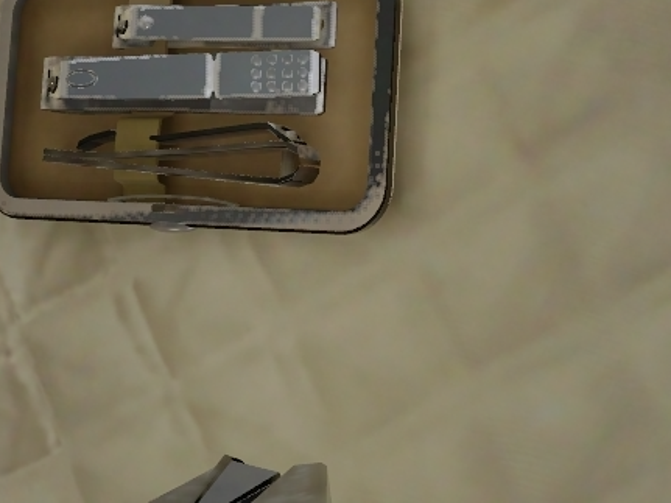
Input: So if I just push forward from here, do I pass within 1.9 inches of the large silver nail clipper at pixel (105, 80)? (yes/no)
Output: no
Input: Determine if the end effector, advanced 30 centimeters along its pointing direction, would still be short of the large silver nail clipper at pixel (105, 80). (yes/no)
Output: no
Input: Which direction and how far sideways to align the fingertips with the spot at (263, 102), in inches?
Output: It comes to 1.1 inches left.
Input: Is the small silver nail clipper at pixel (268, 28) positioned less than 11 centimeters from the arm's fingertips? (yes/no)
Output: no
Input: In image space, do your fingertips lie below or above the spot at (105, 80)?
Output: The fingertips appear below the spot at (105, 80) in the image.
